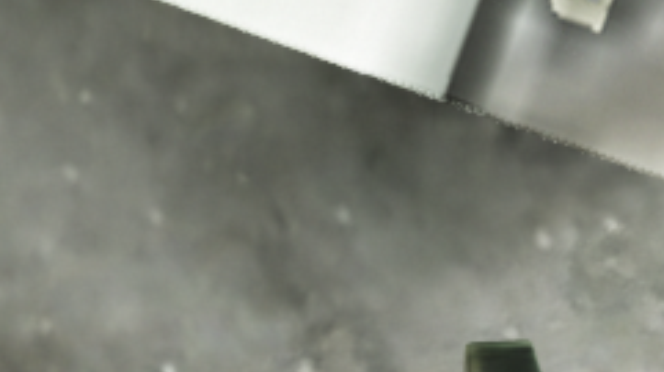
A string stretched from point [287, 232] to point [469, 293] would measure three centimetres.
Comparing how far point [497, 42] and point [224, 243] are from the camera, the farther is point [224, 243].
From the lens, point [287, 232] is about twenty-nine centimetres away.
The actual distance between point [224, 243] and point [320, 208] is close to two centimetres.
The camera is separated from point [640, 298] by twenty-nine centimetres.
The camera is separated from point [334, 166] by twenty-eight centimetres.
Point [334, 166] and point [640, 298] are six centimetres apart.
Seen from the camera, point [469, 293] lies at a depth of twenty-nine centimetres.
